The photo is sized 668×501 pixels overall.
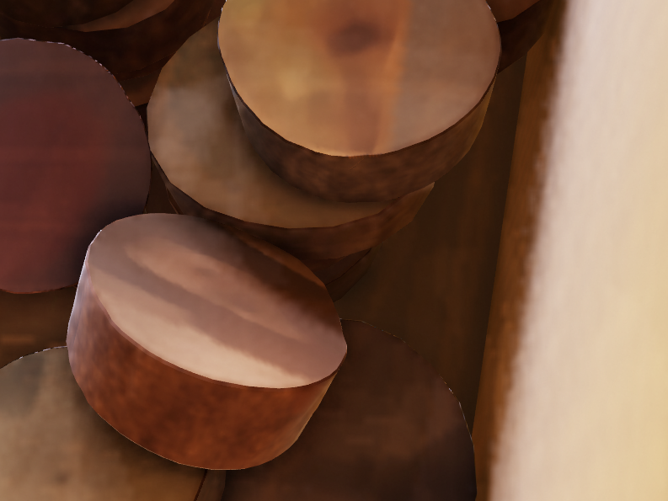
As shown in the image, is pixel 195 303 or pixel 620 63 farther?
pixel 195 303

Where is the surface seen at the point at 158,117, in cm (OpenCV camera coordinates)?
(-3.8, -2.9, 17.7)

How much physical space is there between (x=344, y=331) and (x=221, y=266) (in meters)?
0.04

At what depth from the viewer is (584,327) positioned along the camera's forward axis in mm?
95

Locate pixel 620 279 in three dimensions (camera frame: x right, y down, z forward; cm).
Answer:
(2.8, 0.3, 8.1)

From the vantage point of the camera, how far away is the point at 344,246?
17.7cm

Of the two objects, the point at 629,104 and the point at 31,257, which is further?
the point at 31,257

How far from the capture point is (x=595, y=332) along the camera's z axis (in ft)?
0.29

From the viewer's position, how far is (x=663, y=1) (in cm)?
8.5

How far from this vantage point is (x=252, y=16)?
16.3 cm

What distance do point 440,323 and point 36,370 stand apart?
0.383ft

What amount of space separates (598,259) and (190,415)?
70 millimetres

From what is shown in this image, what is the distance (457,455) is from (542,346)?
0.173ft

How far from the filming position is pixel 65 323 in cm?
18.1

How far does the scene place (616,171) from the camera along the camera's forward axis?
0.09 metres

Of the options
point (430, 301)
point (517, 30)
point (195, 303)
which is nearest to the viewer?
point (195, 303)

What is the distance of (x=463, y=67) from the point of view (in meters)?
0.16
